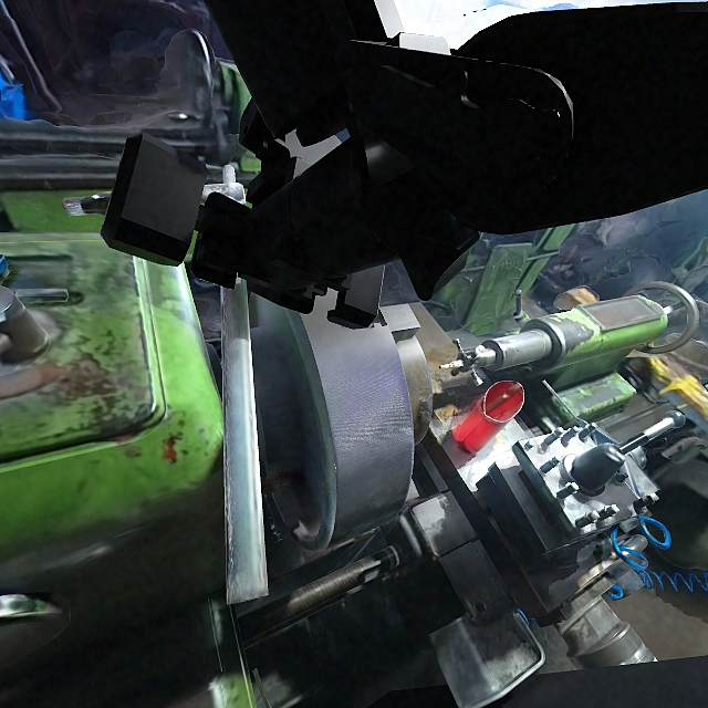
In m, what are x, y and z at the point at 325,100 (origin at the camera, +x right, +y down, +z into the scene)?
(-0.011, -0.096, 0.140)

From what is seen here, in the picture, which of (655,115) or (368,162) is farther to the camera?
(368,162)

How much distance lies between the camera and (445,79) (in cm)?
10.0

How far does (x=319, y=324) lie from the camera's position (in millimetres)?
377

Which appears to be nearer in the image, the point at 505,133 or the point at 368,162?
the point at 505,133

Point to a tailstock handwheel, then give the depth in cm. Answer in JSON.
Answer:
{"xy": [691, 306], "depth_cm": 91.0}

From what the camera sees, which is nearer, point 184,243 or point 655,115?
point 655,115

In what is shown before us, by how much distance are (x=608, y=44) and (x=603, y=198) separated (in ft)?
0.118

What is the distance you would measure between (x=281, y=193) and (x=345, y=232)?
0.056 metres

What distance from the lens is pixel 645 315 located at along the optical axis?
85.9 cm

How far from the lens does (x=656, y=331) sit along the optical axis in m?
0.904

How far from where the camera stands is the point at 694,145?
96 millimetres

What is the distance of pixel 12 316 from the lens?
0.281m

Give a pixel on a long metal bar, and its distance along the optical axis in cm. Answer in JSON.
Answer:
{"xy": [239, 505], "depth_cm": 20.2}

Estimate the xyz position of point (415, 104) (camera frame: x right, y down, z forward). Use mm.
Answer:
(17, -71, 104)

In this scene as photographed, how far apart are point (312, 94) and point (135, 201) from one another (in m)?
0.109

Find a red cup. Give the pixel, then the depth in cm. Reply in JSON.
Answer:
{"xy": [505, 405], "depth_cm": 71.8}

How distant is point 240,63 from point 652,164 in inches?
5.68

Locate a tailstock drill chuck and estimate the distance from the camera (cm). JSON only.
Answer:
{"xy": [490, 356], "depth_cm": 70.0}

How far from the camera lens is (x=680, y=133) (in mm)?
95

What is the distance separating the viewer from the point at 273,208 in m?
0.191
